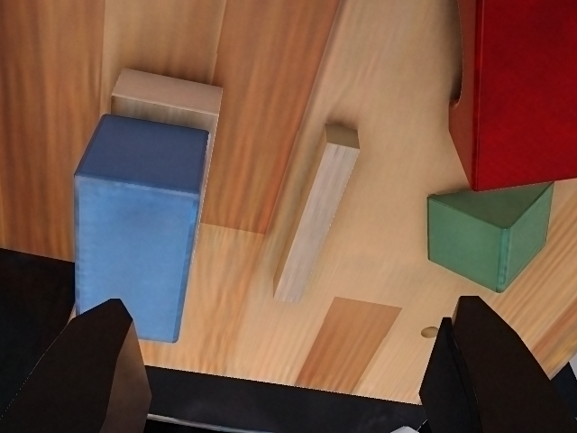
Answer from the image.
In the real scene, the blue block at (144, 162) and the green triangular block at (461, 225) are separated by 103 millimetres, point to point.
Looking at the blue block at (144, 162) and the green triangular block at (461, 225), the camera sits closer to the blue block.
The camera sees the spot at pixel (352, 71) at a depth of 164 millimetres.
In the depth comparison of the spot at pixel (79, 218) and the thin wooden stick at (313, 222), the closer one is the spot at pixel (79, 218).
